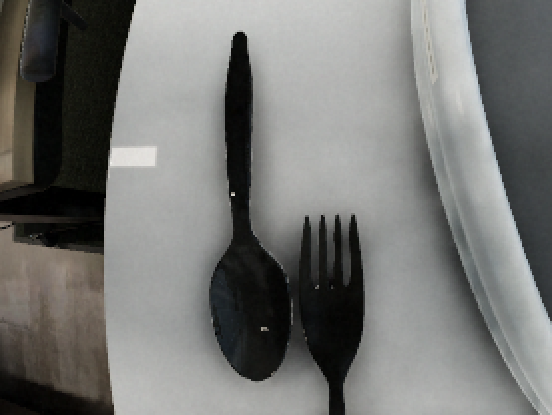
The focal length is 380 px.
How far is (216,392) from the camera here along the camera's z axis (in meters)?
0.14

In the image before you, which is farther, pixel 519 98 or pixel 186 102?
pixel 186 102

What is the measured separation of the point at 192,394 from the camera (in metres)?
0.14

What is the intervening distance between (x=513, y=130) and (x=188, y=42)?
0.14m

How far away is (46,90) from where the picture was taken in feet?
1.20

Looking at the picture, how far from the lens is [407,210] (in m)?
0.14

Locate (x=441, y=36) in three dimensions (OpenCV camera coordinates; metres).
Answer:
(0.053, -0.056, 0.108)

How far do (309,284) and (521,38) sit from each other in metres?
0.12

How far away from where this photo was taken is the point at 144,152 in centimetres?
15.3

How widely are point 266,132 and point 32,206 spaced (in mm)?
672

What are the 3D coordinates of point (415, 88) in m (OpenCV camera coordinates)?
(0.054, -0.047, 0.139)

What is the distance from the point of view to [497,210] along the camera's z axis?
0.10 meters

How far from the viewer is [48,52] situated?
304 millimetres

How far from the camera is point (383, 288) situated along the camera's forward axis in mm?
136

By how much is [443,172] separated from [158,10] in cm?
14.3

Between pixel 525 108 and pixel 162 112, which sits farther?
pixel 162 112

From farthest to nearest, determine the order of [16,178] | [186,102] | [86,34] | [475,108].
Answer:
[86,34], [16,178], [186,102], [475,108]
